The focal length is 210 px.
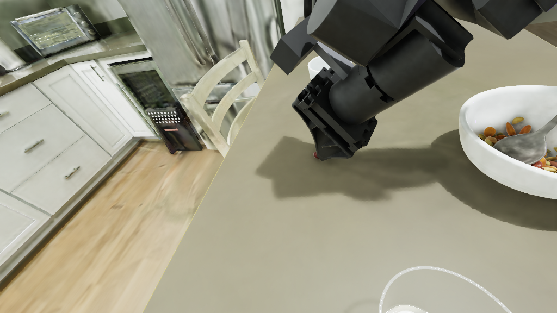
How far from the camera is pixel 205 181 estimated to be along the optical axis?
1.655m

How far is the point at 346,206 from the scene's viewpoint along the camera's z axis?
281 mm

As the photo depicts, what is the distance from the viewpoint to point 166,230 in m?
1.405

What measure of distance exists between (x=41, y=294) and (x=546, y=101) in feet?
7.335

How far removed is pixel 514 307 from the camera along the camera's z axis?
182 mm

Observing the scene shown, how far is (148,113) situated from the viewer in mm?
1721

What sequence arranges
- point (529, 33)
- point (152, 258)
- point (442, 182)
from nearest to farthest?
point (442, 182), point (529, 33), point (152, 258)

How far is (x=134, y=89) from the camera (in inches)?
66.22

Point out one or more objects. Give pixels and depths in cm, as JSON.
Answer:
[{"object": "chair", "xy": [217, 72], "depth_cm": 73.5}, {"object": "black rectangular panel", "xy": [165, 118], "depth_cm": 172.6}]

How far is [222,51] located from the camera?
116.4 centimetres

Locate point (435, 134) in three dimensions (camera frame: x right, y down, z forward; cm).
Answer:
(25.4, -3.6, 33.7)

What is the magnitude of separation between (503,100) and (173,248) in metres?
1.548

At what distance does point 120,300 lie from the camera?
45.12 inches

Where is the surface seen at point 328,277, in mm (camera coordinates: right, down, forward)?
(55, 132, 227)

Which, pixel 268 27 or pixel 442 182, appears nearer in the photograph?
pixel 442 182

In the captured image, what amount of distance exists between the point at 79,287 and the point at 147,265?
0.426 meters

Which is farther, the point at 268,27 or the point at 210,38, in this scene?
the point at 210,38

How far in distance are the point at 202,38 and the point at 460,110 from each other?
117.0cm
